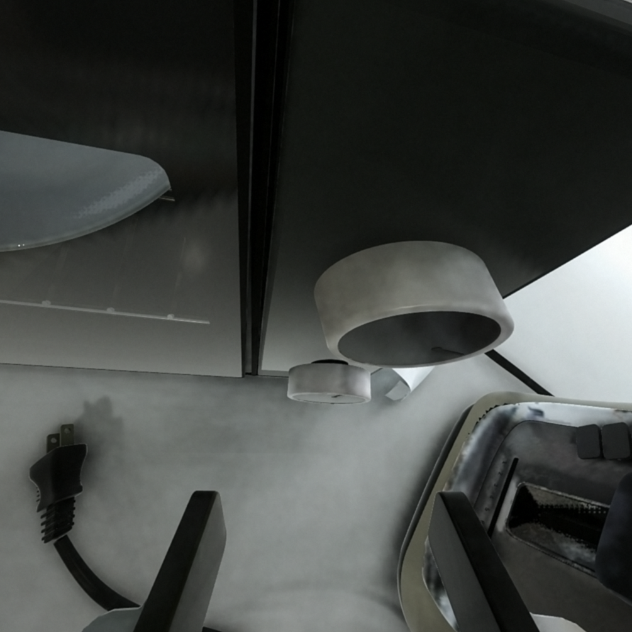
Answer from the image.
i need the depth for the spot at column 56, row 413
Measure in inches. 7.2 inches.
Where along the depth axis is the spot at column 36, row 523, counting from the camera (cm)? 16.8 centimeters.
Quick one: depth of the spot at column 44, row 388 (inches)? 7.3 inches.
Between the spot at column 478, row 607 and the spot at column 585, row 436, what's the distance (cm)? 13.0 centimeters.
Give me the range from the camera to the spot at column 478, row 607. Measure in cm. 6.2 centimeters.
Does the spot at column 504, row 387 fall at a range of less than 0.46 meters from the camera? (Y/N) Y.
